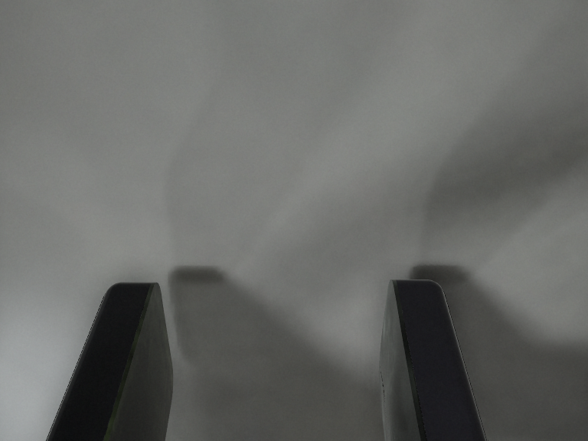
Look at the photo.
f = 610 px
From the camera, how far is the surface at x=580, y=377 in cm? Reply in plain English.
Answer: 10.9 cm or so.
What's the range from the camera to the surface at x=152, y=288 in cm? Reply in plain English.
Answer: I'd say 8.1 cm.
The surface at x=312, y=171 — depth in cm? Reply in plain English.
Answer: Around 8.6 cm.
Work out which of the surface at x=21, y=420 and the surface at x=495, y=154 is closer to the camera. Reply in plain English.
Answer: The surface at x=495, y=154 is closest.
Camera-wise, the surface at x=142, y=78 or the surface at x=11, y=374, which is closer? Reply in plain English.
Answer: Closer: the surface at x=142, y=78
